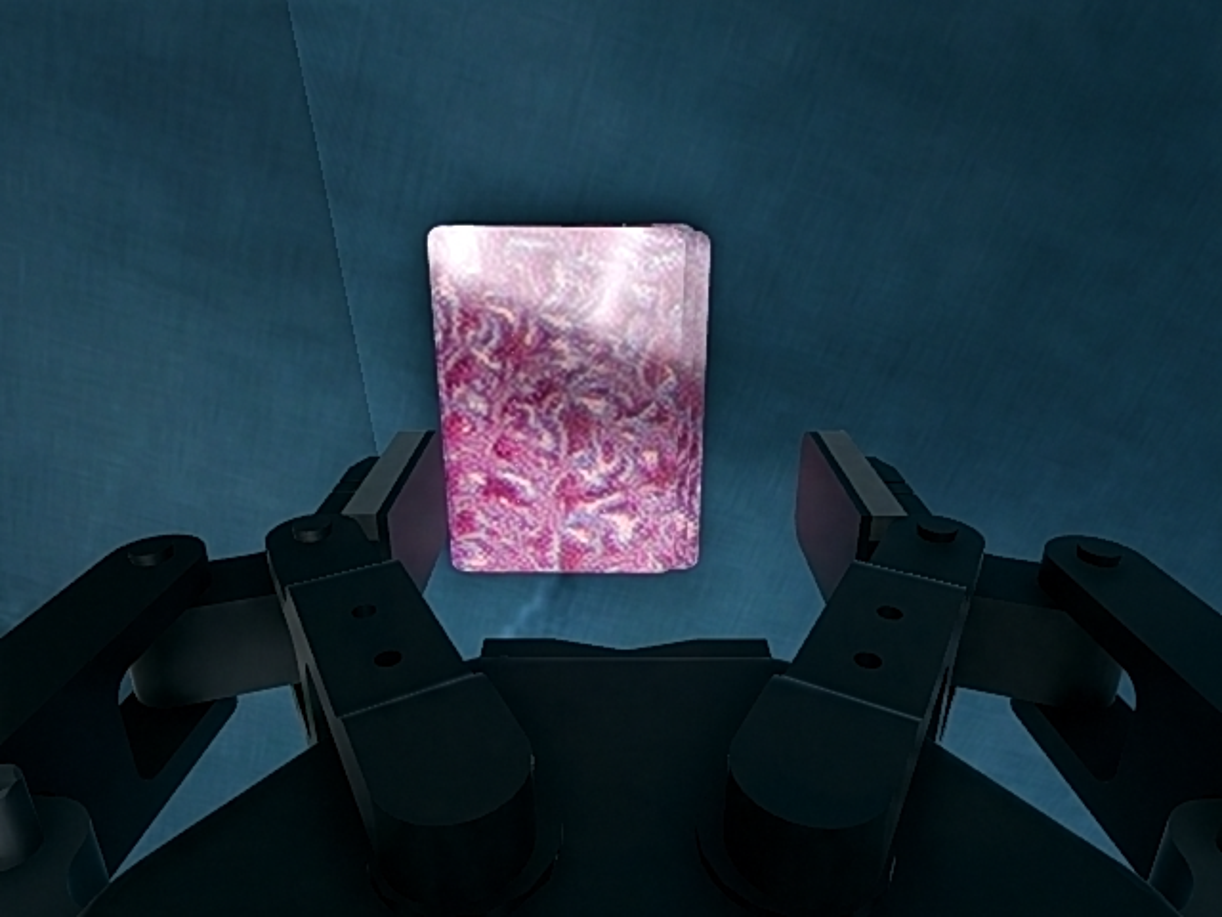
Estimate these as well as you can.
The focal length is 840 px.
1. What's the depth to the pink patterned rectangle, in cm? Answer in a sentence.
I'd say 21 cm.
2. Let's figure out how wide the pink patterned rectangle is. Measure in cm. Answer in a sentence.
I'd put it at 6 cm.
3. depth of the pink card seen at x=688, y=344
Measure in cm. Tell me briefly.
Depth: 19 cm.
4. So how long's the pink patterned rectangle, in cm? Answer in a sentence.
I'd put the pink patterned rectangle at 9 cm.
